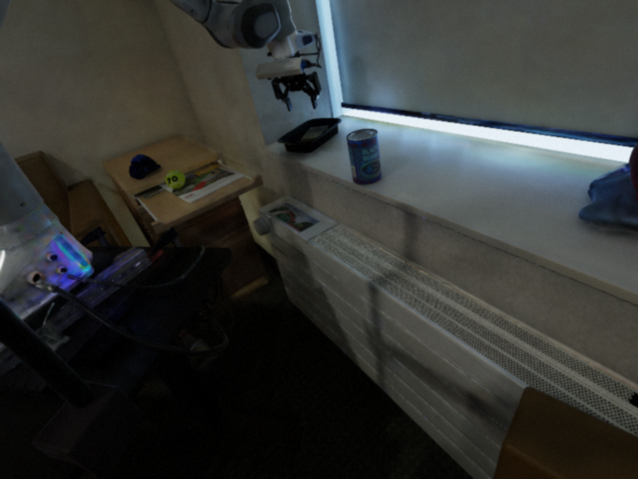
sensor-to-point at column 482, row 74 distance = 0.85 m
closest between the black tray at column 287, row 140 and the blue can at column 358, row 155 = the blue can
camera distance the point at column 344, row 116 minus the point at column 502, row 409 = 0.73 m
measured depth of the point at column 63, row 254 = 0.64 m
